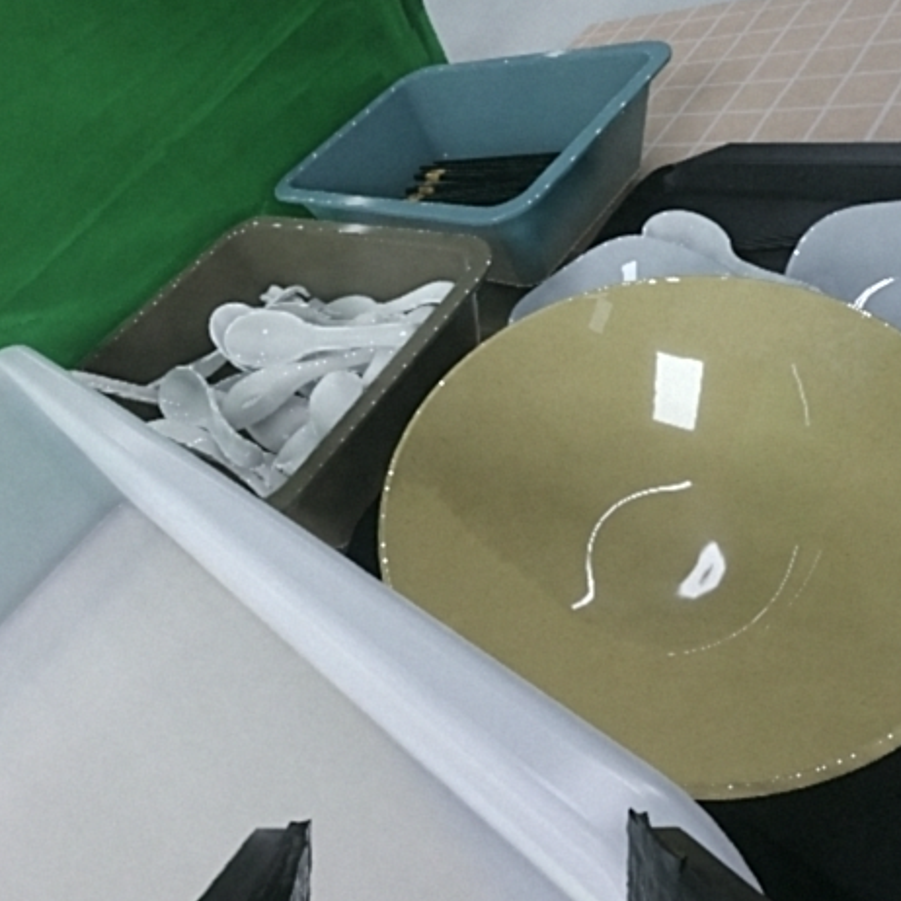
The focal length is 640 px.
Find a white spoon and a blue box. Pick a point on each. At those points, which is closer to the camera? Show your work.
White spoon: at (285, 342), depth ≈ 45.4 cm
Blue box: at (527, 106), depth ≈ 58.4 cm
Comparison: 45.4 < 58.4
Closer: white spoon
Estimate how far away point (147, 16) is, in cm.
49.8
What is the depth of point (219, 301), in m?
0.561
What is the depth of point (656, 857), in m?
0.070
